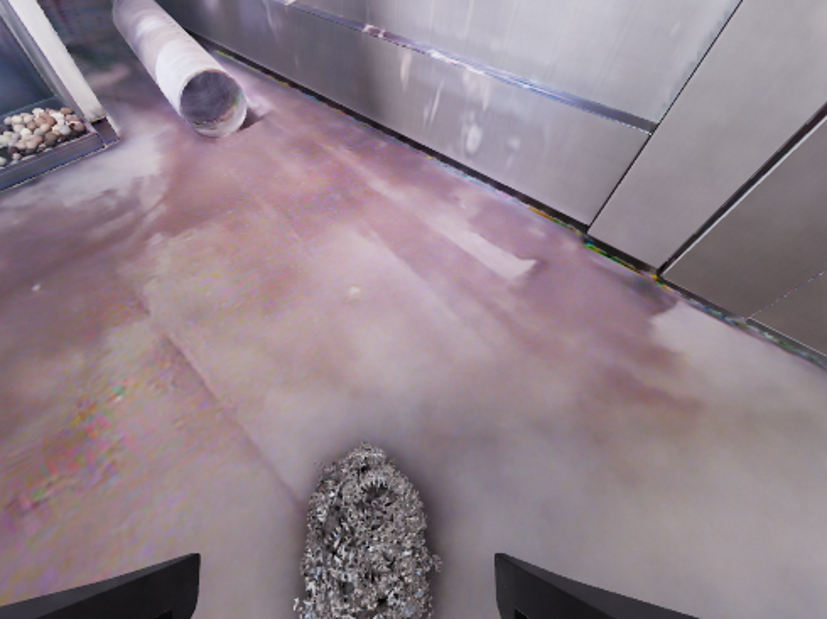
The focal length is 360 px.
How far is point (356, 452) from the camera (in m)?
0.16
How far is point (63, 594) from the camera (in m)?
0.07
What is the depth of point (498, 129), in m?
0.26
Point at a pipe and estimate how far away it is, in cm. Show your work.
Position in the image: (196, 96)
Endpoints: (154, 80), (194, 40)
Apparent size = √((194 - 154)² + (80 - 40)²) = 57 px
Physical size ≈ 5.7 cm
Distance from the camera = focal length · physical size / apparent size = 360 · 5.7 / 57 = 36.0 cm
